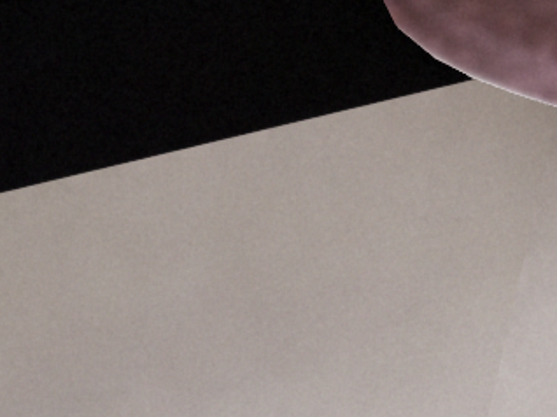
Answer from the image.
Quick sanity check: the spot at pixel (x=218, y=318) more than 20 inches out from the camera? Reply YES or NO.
NO
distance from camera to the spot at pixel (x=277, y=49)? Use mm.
approximately 102 millimetres
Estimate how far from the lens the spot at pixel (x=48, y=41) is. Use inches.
approximately 3.7 inches
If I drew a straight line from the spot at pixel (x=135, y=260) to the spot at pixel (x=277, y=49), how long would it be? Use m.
approximately 0.157 metres
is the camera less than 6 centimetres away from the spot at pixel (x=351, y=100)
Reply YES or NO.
NO
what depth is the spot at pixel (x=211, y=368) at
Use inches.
approximately 11.3 inches
